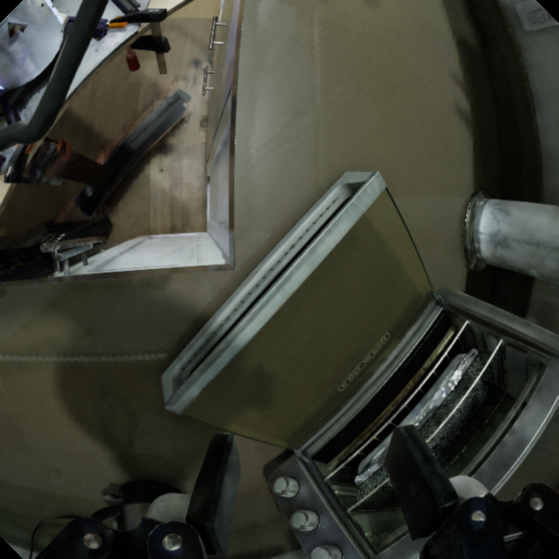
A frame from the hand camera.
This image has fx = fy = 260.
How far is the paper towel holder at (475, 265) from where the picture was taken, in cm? I'd say 42.5 cm.
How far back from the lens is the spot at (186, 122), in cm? 97.6 cm from the camera.
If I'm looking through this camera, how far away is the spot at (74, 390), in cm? It's 25.0 cm away.
